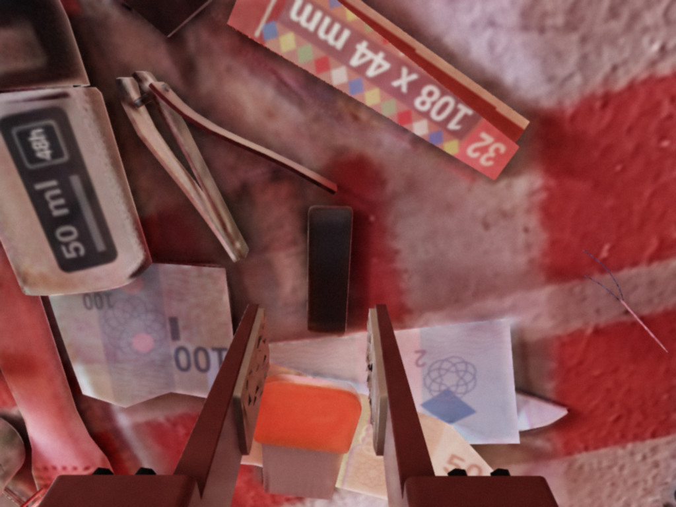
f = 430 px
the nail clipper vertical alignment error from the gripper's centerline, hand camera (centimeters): 6.6 up
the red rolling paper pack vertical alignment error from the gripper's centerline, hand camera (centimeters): 9.0 up
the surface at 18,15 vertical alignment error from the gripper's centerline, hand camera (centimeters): 9.5 up
